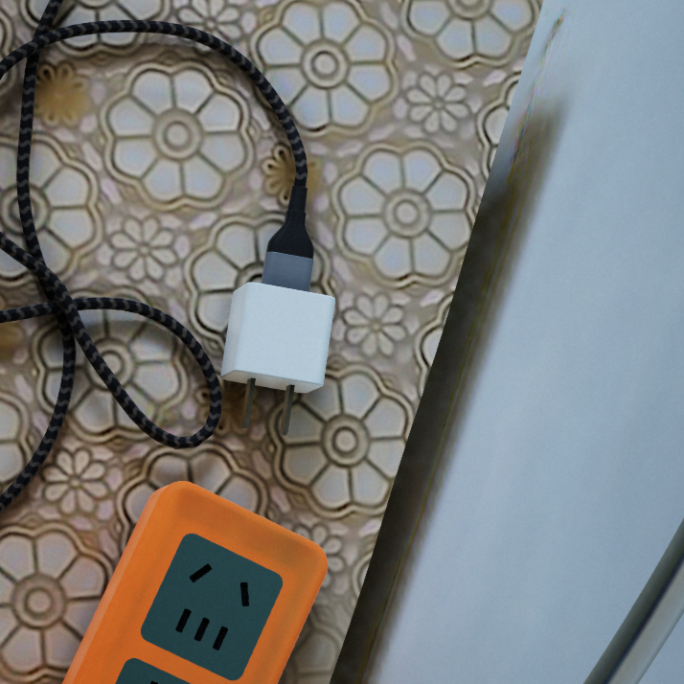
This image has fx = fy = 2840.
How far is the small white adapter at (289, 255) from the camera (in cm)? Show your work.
Actual size ≈ 6.5 cm
Edge pixels: (270, 387), (300, 185)
Apparent size = √((300 - 270)² + (387 - 185)²) = 204 px
Depth = focal length × actual size / apparent size = 2840 × 6.5 / 204 = 90.5 cm
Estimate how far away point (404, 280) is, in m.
0.927
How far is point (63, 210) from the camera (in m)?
0.900
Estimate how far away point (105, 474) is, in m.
0.893
